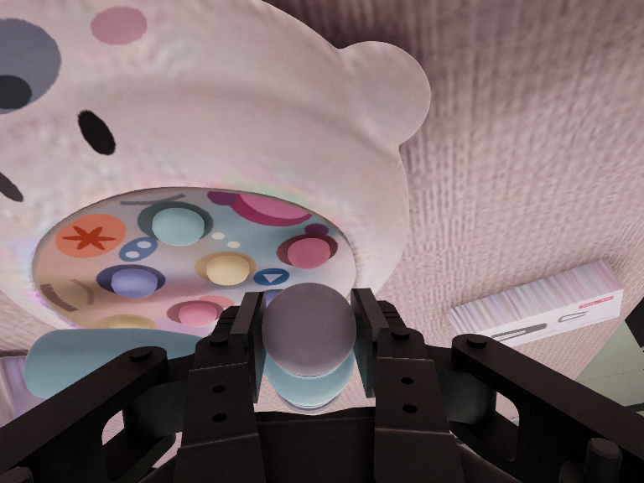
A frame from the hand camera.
Operator: Is the gripper to the left of the white stapler box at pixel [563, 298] in the image? Reply YES or NO.
Robot: YES.
Operator: With 10 inches more along my pointing direction, would I still be short of the white stapler box? Reply YES or NO.
Robot: NO.
